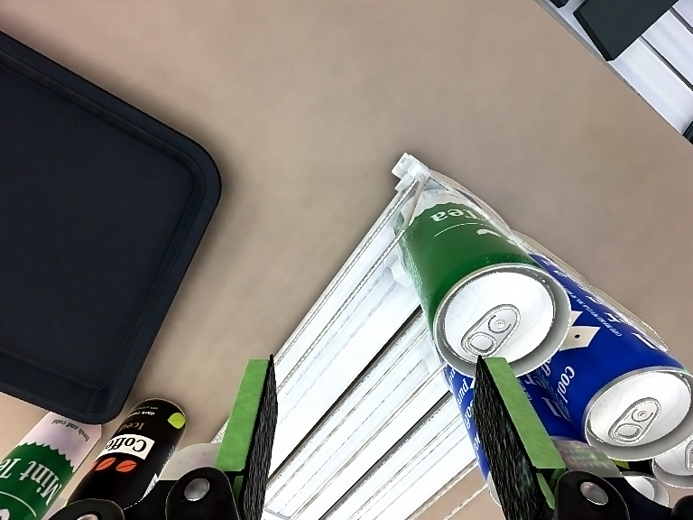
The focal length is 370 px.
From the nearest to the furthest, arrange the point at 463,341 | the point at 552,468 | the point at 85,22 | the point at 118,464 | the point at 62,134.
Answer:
1. the point at 552,468
2. the point at 463,341
3. the point at 85,22
4. the point at 62,134
5. the point at 118,464

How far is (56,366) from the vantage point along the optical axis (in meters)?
0.329

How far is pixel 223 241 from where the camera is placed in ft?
0.938

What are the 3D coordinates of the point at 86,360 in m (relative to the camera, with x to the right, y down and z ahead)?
(-0.227, 0.088, 0.327)

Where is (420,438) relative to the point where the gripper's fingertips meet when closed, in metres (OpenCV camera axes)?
(0.060, 0.128, 0.224)

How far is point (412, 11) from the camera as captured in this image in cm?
22.7

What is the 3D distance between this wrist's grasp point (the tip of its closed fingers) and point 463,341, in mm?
45

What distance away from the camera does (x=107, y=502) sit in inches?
2.81

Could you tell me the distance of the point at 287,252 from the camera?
0.289 metres

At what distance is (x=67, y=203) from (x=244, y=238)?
0.128m

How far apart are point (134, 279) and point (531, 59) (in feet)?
1.060

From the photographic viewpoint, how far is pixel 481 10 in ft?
0.744

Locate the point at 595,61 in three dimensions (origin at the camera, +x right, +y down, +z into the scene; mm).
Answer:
(158, -126, 237)

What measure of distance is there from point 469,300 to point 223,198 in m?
0.198

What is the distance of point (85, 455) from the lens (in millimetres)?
334

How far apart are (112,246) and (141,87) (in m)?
0.118

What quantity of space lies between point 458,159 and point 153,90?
209 mm

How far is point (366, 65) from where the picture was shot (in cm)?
23.9

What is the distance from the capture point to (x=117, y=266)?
29.1cm

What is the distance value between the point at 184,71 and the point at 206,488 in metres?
0.248

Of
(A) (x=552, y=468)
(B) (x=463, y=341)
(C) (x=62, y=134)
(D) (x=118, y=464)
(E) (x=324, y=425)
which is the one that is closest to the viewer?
(A) (x=552, y=468)

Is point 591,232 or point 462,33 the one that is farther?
point 591,232

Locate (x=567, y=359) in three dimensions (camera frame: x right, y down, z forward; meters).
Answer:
(0.106, 0.048, 0.180)

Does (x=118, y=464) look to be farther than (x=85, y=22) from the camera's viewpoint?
Yes

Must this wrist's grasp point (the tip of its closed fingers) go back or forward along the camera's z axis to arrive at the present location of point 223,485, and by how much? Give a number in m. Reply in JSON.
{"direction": "back", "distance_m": 0.050}

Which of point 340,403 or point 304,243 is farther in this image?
point 340,403

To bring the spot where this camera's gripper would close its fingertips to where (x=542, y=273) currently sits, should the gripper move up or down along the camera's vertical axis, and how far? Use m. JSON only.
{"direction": "up", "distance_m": 0.032}
